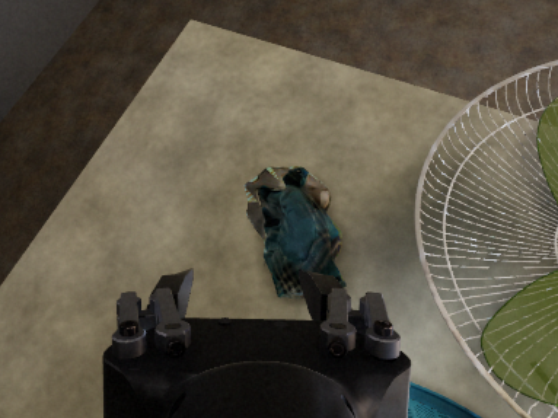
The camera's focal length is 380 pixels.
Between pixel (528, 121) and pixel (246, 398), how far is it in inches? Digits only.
20.0
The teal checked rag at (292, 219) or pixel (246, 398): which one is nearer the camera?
pixel (246, 398)
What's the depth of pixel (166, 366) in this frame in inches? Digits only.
4.2
